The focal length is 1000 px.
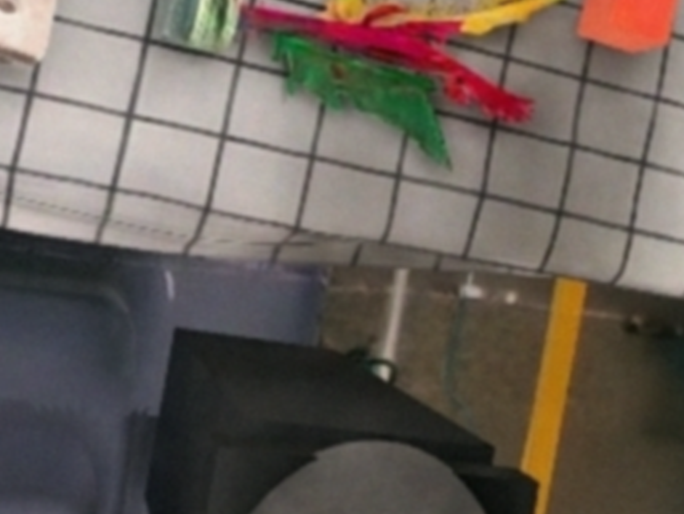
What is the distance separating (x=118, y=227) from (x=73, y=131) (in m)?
0.061

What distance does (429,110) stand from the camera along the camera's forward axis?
0.519 meters

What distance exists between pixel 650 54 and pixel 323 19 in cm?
20.4

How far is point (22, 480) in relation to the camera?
1.646ft

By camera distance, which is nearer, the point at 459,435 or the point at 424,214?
the point at 424,214

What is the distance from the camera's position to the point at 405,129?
0.517m

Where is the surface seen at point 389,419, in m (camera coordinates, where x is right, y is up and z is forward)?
(0.027, -0.092, 0.579)

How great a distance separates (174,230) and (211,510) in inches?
5.46

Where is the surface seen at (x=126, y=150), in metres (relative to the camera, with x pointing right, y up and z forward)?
(-0.106, 0.052, 0.485)

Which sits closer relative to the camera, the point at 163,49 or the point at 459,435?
the point at 163,49

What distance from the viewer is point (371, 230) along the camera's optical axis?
1.711ft

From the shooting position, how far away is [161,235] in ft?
1.714

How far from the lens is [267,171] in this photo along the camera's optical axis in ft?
1.655

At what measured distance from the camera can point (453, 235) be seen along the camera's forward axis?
534 mm

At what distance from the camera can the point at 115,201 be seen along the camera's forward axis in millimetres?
489

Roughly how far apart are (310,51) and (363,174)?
0.229 ft

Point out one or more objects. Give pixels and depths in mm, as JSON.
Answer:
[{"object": "colourful feather shuttlecock", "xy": [381, 33], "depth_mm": 472}]
